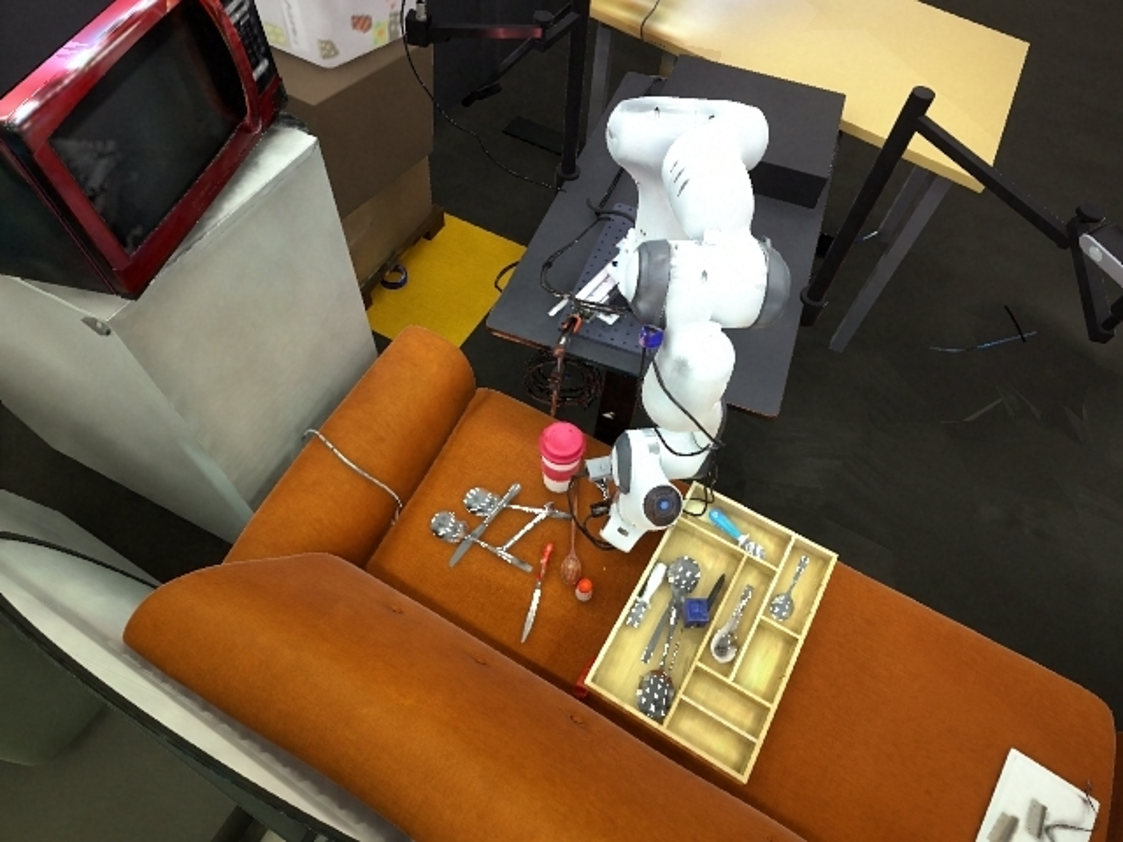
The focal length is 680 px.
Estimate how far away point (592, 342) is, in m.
1.360
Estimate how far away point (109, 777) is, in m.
1.136
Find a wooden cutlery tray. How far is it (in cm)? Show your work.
Location: (723, 706)
Edge pixels: (660, 734), (775, 522)
Size in pixels = sqrt((775 - 660)^2 + (734 - 522)^2) = 241 px
Real size: about 45.3 cm
Depth = focal length * real size / size in pixels = 680 * 45.3 / 241 = 127.8 cm
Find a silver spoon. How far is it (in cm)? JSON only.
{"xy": [444, 521], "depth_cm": 145.7}
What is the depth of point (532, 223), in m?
2.610
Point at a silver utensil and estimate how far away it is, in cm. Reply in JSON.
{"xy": [655, 690], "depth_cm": 119.6}
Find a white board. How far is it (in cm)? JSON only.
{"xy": [1043, 818], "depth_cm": 120.3}
